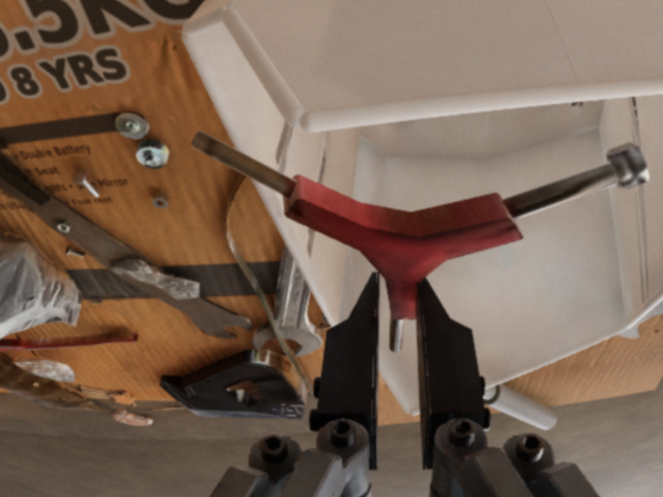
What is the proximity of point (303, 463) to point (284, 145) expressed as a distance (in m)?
0.13

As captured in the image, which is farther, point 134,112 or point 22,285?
point 22,285

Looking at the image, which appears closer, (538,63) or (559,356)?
(538,63)

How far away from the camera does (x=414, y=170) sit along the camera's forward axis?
31.0 centimetres

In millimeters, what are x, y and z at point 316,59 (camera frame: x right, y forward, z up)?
(-3, 105, 35)

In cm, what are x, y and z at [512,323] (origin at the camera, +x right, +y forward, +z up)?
(8.2, 26.1, -3.5)

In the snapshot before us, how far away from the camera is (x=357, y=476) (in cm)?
11.2

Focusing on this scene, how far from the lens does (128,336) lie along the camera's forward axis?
19.44 inches

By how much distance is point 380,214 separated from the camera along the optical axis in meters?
0.15

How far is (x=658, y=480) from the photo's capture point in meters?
1.36

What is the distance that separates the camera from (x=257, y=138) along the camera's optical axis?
0.18 m

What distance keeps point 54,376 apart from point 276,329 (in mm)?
253

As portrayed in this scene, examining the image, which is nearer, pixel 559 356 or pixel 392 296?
pixel 392 296

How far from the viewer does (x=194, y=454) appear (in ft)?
2.86

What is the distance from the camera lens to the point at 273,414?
1.911ft

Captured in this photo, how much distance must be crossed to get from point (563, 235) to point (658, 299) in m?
0.08

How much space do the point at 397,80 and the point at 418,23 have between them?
0.063 ft
